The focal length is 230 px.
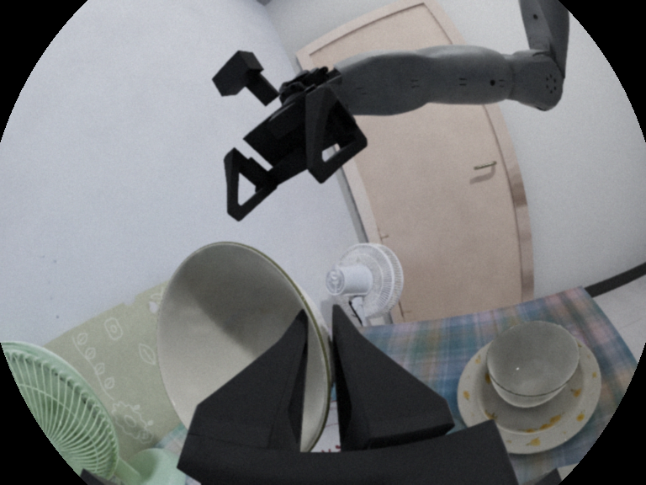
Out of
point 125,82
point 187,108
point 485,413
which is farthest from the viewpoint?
point 187,108

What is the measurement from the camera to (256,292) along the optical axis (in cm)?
15.8

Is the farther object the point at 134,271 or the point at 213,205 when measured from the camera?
the point at 213,205

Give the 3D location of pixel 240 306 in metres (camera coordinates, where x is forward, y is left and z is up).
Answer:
(0.163, 0.062, -0.048)

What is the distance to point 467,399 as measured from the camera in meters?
0.212

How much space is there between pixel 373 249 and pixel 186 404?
0.801 metres

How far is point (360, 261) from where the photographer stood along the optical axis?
89.2 cm

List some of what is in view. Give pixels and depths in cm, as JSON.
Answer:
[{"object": "bowl", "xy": [535, 364], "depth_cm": 19.8}]

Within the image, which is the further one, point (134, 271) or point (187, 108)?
point (187, 108)

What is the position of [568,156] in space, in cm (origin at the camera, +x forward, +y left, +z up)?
(68.7, -132.7, 46.7)

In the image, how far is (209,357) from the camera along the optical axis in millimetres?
148

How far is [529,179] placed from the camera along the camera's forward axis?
860 mm

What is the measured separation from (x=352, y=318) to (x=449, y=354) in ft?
2.728

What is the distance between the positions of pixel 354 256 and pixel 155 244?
699 millimetres

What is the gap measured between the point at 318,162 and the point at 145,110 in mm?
633

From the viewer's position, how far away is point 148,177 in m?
0.438

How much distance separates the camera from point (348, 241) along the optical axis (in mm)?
1312

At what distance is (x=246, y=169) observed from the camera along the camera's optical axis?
0.224 metres
